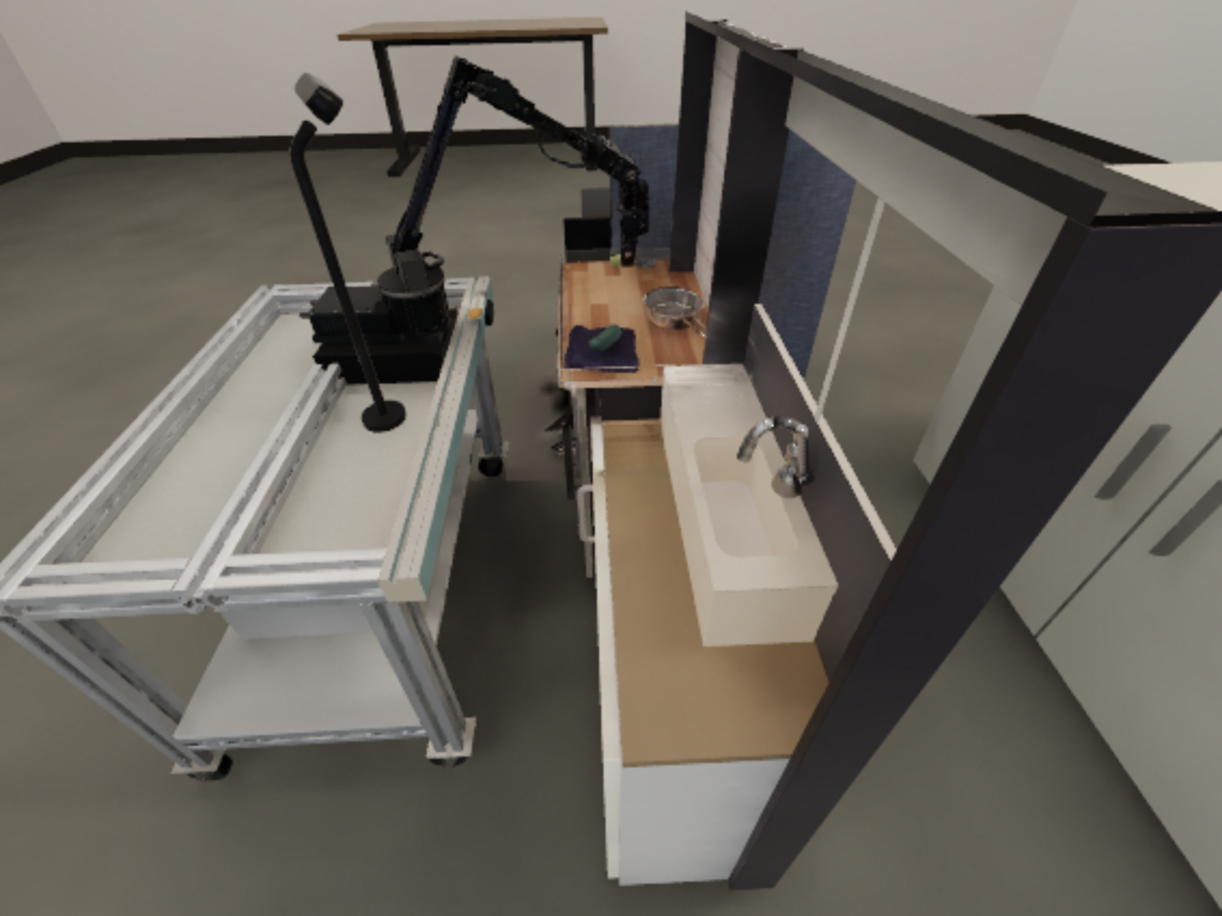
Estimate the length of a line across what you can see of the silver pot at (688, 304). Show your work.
Physical span ≈ 9.5 cm
Edge pixels: (644, 303), (700, 313)
Span in pixels = √((700 - 644)² + (313 - 303)²) = 57 px
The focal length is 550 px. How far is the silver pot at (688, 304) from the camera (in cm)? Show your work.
Depth = focal length × physical span / span in pixels = 550 × 9.5 / 57 = 91.7 cm
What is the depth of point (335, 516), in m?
0.66
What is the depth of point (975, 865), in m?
0.76
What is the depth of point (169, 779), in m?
0.86
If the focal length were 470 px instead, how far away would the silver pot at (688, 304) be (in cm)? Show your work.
Depth = focal length × physical span / span in pixels = 470 × 9.5 / 57 = 78.3 cm
